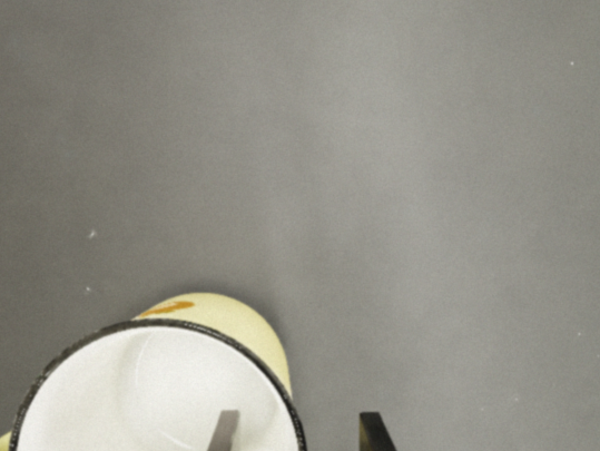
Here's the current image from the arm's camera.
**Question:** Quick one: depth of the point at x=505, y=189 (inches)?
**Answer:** about 9.3 in

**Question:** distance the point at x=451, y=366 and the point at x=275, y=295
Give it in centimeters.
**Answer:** about 9.8 cm

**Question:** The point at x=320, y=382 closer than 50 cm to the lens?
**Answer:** yep

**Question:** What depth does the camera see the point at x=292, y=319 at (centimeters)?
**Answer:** about 23.3 cm

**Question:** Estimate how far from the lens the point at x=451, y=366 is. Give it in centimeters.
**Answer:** about 23.7 cm

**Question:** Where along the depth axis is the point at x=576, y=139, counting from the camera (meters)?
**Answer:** about 0.236 m

